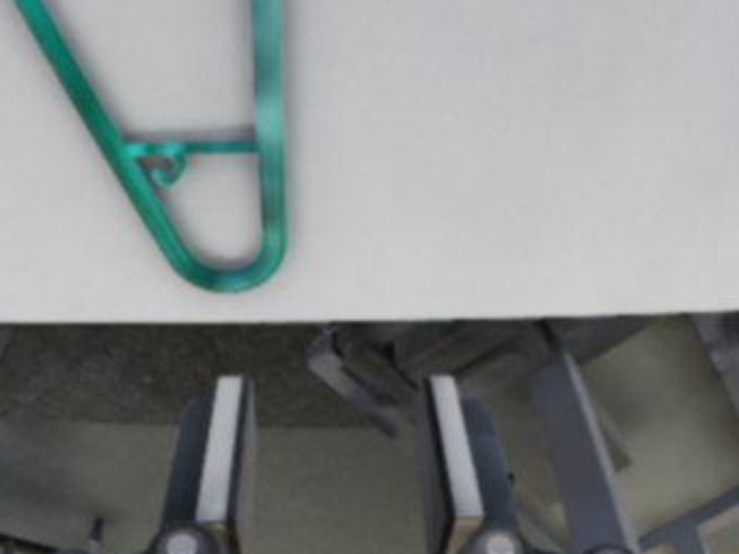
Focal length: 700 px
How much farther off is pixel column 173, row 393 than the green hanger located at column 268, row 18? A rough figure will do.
1.13 metres.
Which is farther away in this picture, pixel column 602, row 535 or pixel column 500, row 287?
Pixel column 602, row 535.
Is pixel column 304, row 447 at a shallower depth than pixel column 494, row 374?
Nope.
